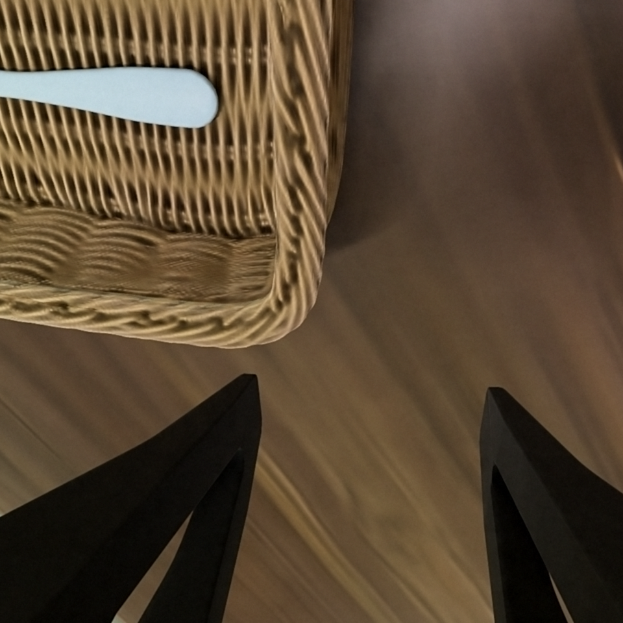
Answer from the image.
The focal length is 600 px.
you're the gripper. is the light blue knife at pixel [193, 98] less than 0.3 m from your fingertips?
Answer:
Yep
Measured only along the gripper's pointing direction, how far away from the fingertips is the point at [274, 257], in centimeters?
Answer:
Something like 11.4 cm.
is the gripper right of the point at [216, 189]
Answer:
Yep
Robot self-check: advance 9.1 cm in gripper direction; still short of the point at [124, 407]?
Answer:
Yep
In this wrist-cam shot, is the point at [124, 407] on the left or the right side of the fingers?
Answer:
left
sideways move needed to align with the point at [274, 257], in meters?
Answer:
0.043 m to the left, roughly.
